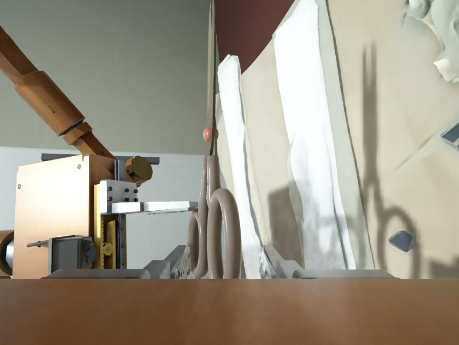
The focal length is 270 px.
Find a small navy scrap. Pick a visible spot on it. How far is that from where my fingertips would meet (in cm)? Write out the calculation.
Where the fingertips would meet: pixel (224, 260), depth ≈ 14.4 cm
Small navy scrap: pixel (404, 238), depth ≈ 22.3 cm
Ahead = object depth - fingertip depth = 22.3 - 14.4 = 7.9 cm
Right of the fingertips ≈ 14.5 cm
Down from the fingertips ≈ 0.7 cm
Distance = sqrt(ahead^2 + right^2 + down^2) = sqrt(7.9^2 + 14.5^2 + 0.7^2) = 16.5 cm
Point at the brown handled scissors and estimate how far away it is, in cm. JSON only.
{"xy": [215, 197], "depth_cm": 17.5}
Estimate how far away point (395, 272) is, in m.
0.231
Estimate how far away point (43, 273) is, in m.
0.222
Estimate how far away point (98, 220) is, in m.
0.216
